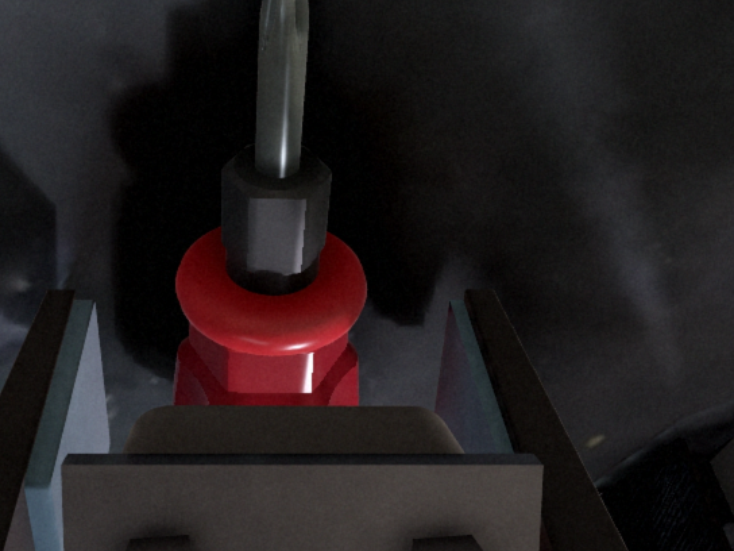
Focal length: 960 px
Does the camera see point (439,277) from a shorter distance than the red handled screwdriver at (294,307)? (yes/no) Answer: no
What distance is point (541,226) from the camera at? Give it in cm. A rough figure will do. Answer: approx. 15 cm
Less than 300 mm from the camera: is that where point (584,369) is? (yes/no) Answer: yes
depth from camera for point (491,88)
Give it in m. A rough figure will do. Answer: approx. 0.13 m
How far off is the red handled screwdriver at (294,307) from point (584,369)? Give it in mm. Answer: approx. 69 mm
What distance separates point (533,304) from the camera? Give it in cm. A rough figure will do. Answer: approx. 16 cm
